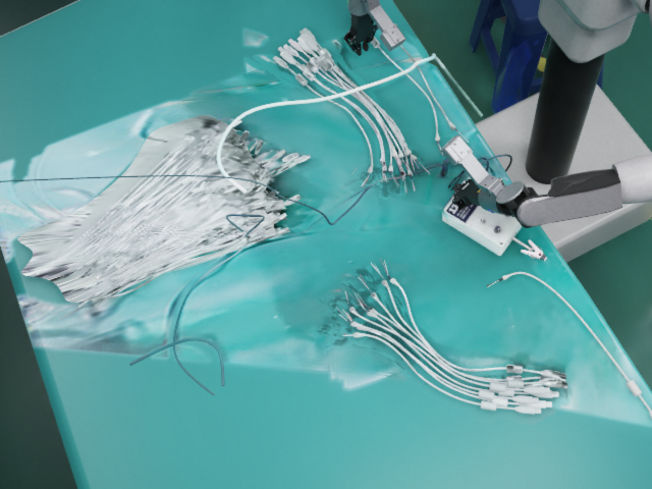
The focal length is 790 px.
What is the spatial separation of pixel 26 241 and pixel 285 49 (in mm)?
813

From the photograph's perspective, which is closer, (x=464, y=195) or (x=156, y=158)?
(x=464, y=195)

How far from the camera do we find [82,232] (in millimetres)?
1906

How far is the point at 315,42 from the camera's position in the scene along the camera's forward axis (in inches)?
80.58

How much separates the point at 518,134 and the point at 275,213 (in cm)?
92.7

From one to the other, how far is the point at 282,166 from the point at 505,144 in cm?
82.4

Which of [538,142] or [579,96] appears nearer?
[579,96]

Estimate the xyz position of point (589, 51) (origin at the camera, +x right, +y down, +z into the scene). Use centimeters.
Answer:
(56.5, -41.4, 169.3)

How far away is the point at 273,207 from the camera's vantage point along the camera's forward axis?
187.6cm

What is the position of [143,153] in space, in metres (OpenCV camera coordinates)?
(-0.462, -0.231, 1.995)

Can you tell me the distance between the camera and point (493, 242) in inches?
67.71

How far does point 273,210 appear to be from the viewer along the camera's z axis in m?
1.874

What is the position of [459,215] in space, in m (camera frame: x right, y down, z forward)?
(0.297, -0.064, 1.749)

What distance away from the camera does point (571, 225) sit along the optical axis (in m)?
2.274

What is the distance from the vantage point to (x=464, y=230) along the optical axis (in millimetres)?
1775

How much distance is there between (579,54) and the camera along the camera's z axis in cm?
170.6

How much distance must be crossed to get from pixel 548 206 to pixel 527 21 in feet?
3.607

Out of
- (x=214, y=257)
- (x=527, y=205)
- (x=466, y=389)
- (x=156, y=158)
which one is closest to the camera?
(x=527, y=205)

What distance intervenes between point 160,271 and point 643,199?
1061 mm

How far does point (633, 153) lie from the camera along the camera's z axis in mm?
2338

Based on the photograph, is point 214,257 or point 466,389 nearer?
point 466,389

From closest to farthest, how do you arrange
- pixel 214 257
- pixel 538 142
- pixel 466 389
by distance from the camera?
pixel 466 389 < pixel 214 257 < pixel 538 142

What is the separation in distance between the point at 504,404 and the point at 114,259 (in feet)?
3.072
